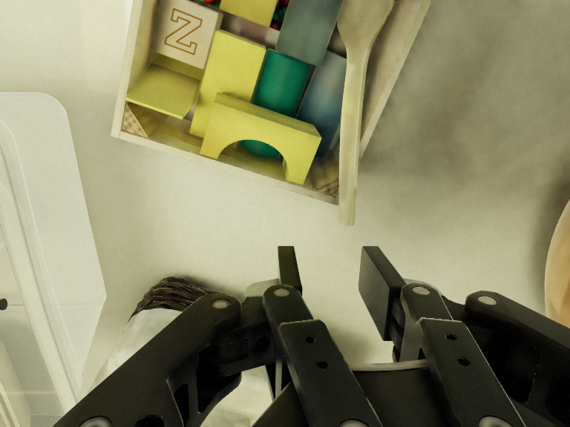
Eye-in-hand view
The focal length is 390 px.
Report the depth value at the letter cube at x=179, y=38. roughly 21.4 cm
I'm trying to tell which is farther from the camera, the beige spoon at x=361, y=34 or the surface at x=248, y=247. the surface at x=248, y=247
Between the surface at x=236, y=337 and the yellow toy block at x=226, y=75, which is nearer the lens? the surface at x=236, y=337
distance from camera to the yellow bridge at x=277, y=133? roughly 21.2 cm
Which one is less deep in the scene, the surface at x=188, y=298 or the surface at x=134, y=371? the surface at x=134, y=371
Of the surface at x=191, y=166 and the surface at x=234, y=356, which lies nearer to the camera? the surface at x=234, y=356
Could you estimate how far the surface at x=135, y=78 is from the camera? roughly 20.5 cm
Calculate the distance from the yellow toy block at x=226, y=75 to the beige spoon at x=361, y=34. roughly 8.1 cm
